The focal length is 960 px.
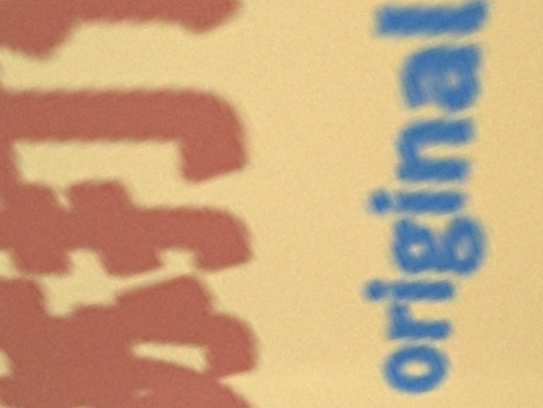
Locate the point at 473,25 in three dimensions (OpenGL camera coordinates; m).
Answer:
(0.011, 0.010, -0.051)

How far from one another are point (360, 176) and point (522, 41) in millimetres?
12

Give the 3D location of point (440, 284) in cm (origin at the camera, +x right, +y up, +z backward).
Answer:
(1.1, -0.5, -6.1)

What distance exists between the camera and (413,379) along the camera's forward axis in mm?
66

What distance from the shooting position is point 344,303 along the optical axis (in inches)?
2.46

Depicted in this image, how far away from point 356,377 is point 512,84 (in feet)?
0.080

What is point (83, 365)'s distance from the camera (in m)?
0.066

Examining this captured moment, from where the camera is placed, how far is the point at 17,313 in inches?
2.51

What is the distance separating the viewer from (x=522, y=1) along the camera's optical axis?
5.0 centimetres

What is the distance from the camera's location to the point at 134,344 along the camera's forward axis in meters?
0.065

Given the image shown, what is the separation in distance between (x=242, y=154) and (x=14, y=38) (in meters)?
0.014

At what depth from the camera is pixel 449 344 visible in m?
0.064

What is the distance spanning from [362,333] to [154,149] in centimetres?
1.9

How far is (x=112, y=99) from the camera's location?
0.054 m

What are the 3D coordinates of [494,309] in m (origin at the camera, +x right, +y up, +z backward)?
(0.015, -0.007, -0.062)

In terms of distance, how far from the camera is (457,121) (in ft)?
0.178
